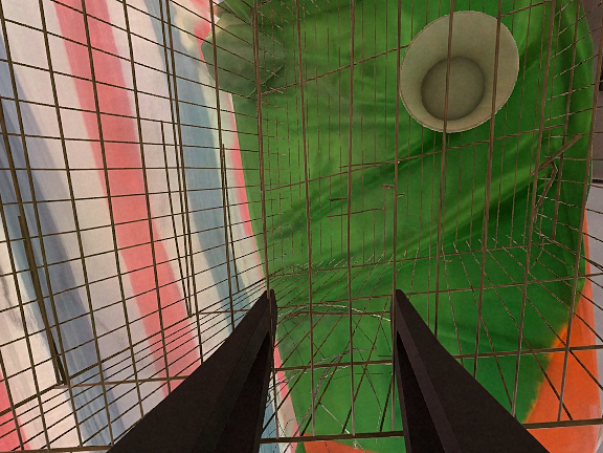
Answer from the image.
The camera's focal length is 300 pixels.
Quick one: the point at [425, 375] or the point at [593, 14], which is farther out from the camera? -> It would be the point at [593, 14].
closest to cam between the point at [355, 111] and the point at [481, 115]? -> It's the point at [481, 115].
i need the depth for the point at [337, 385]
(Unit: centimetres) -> The camera is 49.6cm from the point at [337, 385].
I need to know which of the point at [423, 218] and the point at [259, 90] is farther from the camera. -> Looks like the point at [423, 218].
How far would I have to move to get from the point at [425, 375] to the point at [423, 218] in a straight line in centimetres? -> Roughly 35.5cm in a straight line.
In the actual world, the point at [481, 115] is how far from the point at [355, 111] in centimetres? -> Around 20.7cm.
